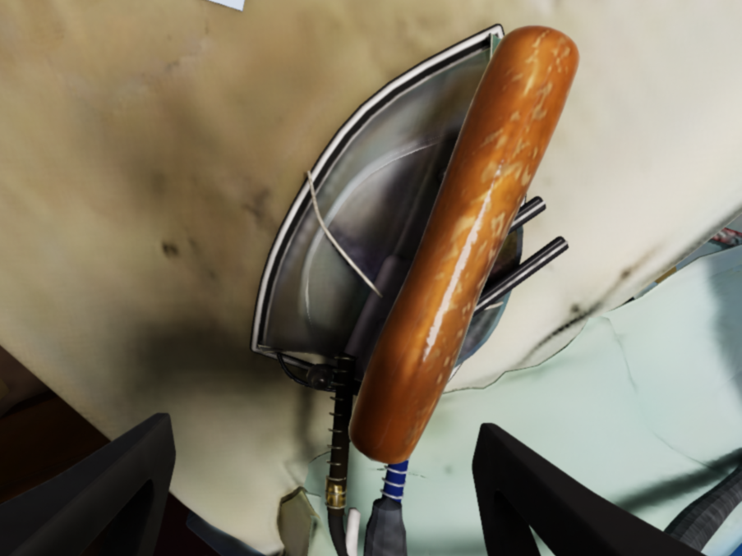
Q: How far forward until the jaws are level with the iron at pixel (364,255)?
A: Approx. 0.130 m.
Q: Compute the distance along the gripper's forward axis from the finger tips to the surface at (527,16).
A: 0.201 m forward.
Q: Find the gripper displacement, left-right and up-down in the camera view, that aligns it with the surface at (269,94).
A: Go 0.031 m left and 0.059 m up.
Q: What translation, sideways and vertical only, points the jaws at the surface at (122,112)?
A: Approximately 0.107 m left and 0.051 m up.
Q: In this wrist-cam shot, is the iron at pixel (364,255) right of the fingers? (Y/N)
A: Y
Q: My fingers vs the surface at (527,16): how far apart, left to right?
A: Should be 0.099 m right.
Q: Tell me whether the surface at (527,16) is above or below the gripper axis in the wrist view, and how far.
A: About 0.094 m up.
